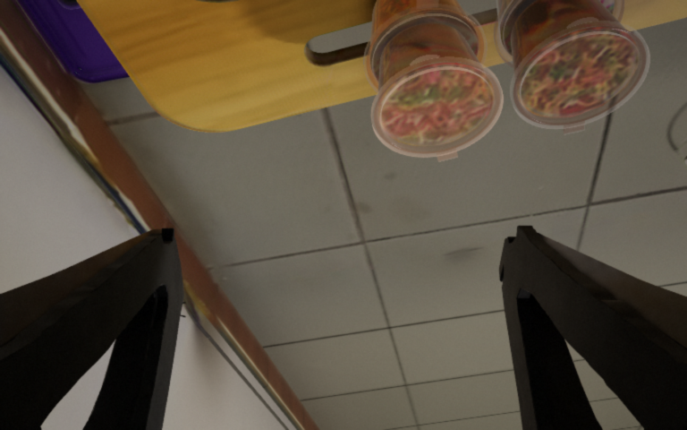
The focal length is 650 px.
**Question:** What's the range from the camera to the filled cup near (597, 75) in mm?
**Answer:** Around 261 mm

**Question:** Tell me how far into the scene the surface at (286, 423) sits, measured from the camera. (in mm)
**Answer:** Around 1284 mm

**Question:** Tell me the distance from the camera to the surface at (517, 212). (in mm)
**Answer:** Around 866 mm

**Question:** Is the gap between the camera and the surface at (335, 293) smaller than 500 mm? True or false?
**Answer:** False

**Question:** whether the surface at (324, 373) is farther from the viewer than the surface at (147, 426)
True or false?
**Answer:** True

